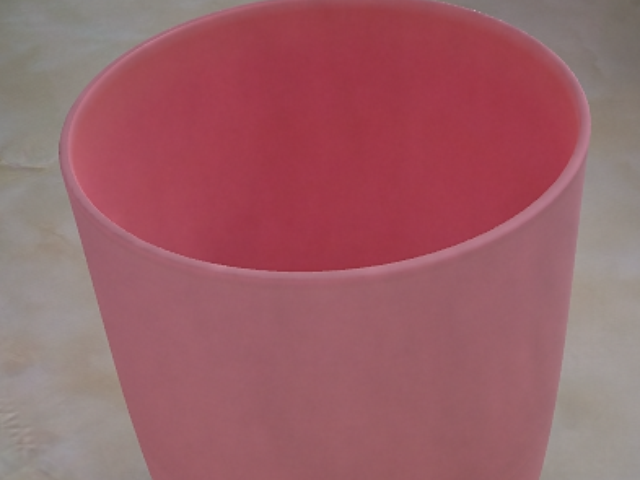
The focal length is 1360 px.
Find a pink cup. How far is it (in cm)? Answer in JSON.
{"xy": [276, 223], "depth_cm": 25.8}
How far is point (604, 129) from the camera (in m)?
0.382
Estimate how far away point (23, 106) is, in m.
0.408
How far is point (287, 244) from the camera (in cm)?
26.2
